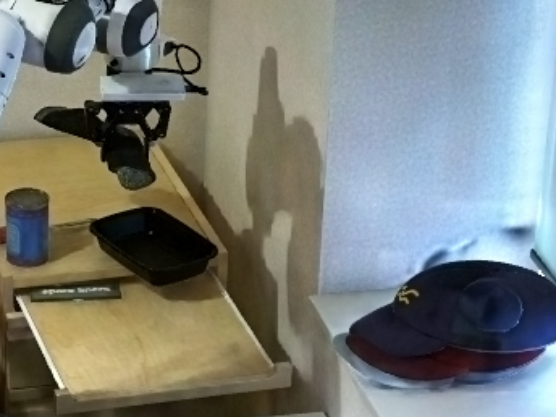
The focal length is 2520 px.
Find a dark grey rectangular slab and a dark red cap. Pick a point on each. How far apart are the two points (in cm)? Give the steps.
Dark grey rectangular slab: pixel (112, 293), depth: about 424.4 cm
Dark red cap: pixel (464, 362), depth: about 380.5 cm
Gap in the image plane: about 54.7 cm
Depth gap = 424.4 - 380.5 = 43.9 cm
Total distance = sqrt(gap in the image plane^2 + depth gap^2) = sqrt(54.7^2 + 43.9^2) = 70.1 cm
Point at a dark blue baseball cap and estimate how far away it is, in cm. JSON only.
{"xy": [488, 290], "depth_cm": 376.0}
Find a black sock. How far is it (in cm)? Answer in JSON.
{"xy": [118, 144], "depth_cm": 415.3}
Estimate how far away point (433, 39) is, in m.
3.901
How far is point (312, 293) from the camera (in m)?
4.114
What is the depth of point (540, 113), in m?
4.003
